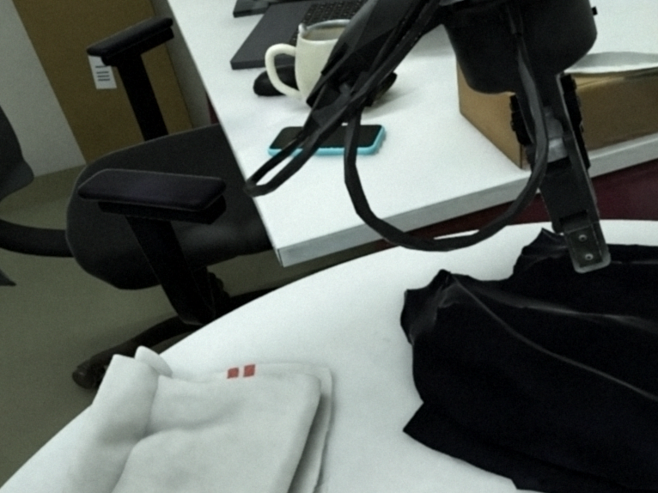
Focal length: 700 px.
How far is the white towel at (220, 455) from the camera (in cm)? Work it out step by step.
Physical size ≈ 17.0 cm
Edge pixels: (74, 448), (321, 460)
Size in the image = √((321 − 74)² + (460 − 448)²) = 247 px
Distance = focal length × physical size ÷ size in the image = 700 × 17.0 ÷ 247 = 48.2 cm
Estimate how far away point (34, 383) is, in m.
1.759
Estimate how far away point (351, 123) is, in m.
0.281
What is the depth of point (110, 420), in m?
0.510
